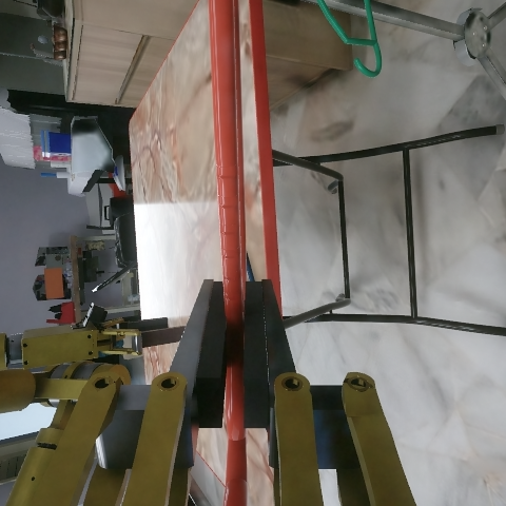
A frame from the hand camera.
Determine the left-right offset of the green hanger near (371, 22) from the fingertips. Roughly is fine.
Something like 0.13 metres right.
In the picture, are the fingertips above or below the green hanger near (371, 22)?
In the picture, the fingertips are below the green hanger near (371, 22).
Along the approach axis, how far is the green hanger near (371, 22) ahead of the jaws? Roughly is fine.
I'd say 0.31 metres.
